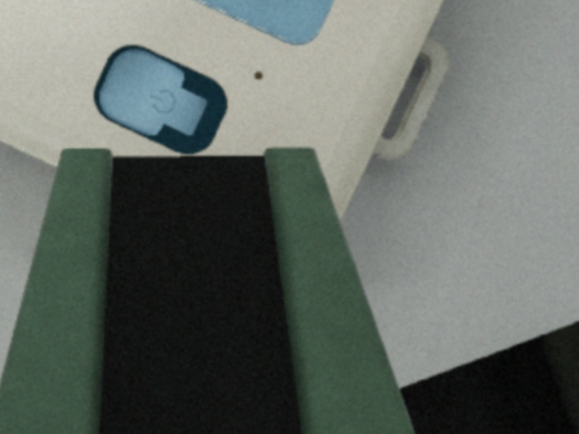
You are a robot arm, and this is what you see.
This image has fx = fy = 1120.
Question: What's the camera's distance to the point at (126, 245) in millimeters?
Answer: Approx. 89mm

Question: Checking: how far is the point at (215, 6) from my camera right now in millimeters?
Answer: Approx. 162mm

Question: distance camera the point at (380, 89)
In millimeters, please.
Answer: Approx. 166mm

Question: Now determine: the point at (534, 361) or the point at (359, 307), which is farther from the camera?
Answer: The point at (534, 361)

